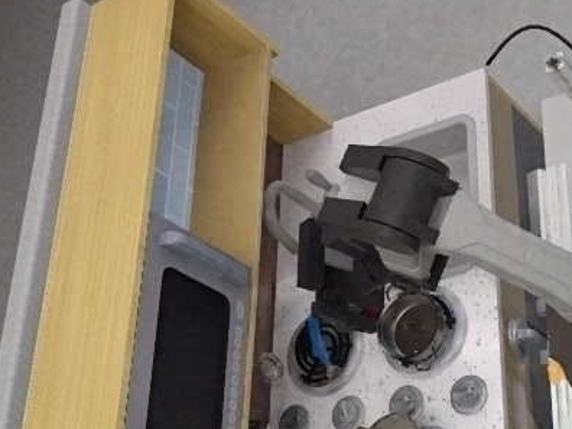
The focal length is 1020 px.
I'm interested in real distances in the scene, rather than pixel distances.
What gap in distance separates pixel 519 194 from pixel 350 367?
0.369 meters

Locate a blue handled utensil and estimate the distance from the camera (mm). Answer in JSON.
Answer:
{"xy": [322, 354], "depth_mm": 1495}

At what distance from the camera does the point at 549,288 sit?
1020mm

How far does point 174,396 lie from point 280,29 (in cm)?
185.1

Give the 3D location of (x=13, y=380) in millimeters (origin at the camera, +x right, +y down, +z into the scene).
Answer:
(-346, 211, 1288)

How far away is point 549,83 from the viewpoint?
223.5 centimetres

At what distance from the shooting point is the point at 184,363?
120.9 cm

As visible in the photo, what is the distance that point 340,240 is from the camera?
126.4 centimetres

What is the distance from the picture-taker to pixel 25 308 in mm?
1333

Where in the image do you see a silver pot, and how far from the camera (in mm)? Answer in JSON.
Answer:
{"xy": [426, 332], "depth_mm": 1412}

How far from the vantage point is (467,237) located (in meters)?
0.997

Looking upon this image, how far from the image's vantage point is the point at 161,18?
1342mm

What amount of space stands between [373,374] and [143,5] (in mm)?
609

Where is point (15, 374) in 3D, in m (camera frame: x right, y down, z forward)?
(-0.345, 0.205, 1.292)

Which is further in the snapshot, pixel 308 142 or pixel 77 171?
pixel 308 142

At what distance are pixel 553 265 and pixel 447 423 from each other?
1.356ft

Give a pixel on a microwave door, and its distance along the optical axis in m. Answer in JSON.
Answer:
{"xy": [182, 328], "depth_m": 1.222}

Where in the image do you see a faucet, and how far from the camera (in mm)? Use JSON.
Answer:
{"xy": [275, 223], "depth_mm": 1447}

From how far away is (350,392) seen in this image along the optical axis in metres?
1.477

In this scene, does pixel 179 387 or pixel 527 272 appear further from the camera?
pixel 179 387

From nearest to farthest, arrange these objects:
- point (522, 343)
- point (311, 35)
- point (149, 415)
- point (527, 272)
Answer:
point (527, 272) → point (149, 415) → point (522, 343) → point (311, 35)
